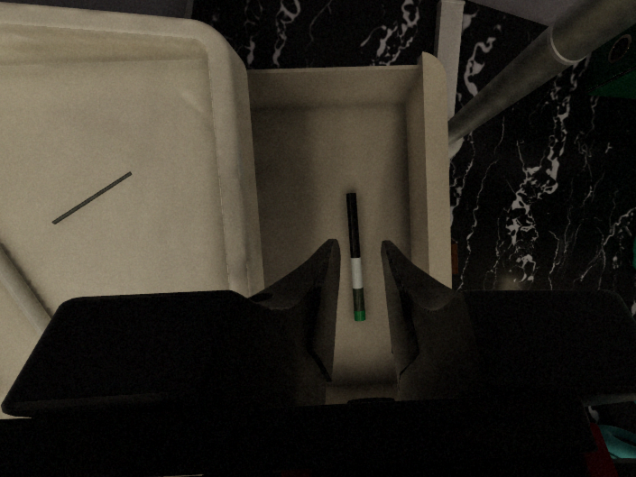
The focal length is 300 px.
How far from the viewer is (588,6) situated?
0.110m

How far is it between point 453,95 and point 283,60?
0.231 metres

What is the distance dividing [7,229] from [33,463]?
0.810 feet

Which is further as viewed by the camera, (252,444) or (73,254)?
(73,254)

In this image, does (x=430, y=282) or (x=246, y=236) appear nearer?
(x=430, y=282)

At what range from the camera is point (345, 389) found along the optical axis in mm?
272

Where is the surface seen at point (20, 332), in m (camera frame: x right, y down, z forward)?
(-0.178, 0.059, 0.226)

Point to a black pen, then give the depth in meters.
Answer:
(358,282), 0.259 meters

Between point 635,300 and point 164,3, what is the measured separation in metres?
0.781

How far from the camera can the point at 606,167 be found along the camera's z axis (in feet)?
1.162

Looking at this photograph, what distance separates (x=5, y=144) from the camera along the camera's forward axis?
217 millimetres

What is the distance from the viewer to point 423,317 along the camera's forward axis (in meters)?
0.061

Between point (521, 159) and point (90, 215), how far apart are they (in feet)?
1.539

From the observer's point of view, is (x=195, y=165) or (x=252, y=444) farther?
(x=195, y=165)

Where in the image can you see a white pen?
(32, 315)

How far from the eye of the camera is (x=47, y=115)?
21.0cm

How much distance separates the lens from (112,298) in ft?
0.129

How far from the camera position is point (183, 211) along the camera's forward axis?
0.656ft

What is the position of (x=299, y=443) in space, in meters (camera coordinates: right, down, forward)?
(-0.001, 0.019, 0.028)
